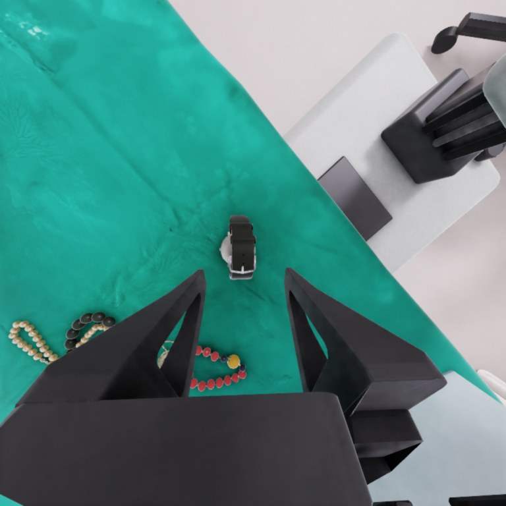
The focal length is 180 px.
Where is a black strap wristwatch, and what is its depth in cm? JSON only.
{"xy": [244, 247], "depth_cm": 14.3}
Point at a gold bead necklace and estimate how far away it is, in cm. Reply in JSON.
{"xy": [20, 344], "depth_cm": 21.5}
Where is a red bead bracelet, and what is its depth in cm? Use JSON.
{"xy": [234, 362], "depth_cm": 21.8}
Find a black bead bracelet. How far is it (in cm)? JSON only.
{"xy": [76, 328], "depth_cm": 20.9}
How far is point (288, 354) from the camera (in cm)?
23.0
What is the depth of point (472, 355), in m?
0.74
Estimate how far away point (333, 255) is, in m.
0.21
